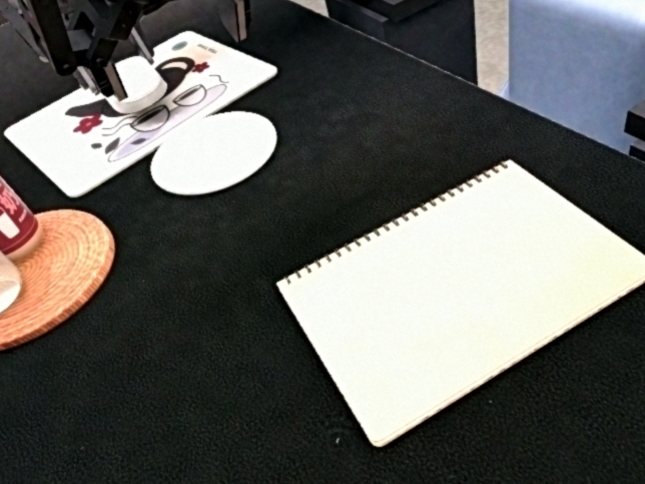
**closest to cam between the cream notebook and the orange woven round coaster located at 81,239? Answer in a sentence.**
The cream notebook is closer.

**Estimate the cream notebook's real width, not how big it looks in the image. Measure in centimetres. Tell me briefly.**
Roughly 21.4 cm.

**distance from the cream notebook located at 474,245 to the white round coaster located at 181,165 in centimetres? Tell me briefly.**
roughly 30.4 cm

**depth of the white round coaster located at 181,165
Measure in centimetres. Answer in a sentence.**
The white round coaster located at 181,165 sits about 53.8 cm away.

